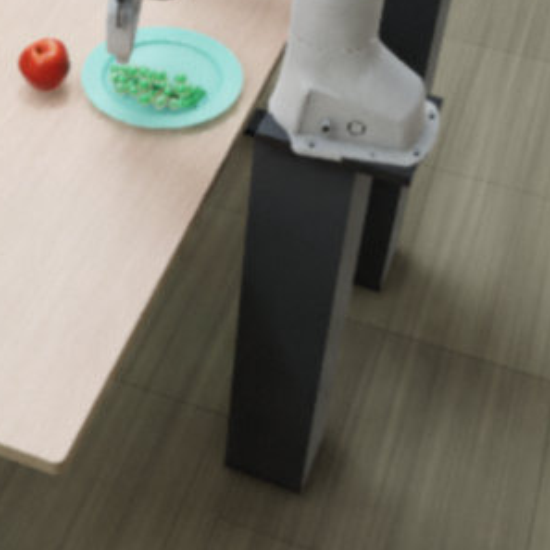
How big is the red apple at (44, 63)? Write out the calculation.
Actual size ≈ 7.8 cm
Edge pixels: (44, 39), (44, 92)
Size in pixels = 92 - 39 = 53 px
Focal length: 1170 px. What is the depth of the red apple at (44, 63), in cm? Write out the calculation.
Distance = focal length * actual size / size in pixels = 1170 * 7.8 / 53 = 172.2 cm
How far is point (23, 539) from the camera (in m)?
1.941
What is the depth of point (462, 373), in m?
2.220
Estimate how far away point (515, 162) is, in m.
2.668
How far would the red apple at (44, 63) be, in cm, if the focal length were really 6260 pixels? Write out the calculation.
Distance = focal length * actual size / size in pixels = 6260 * 7.8 / 53 = 921.3 cm
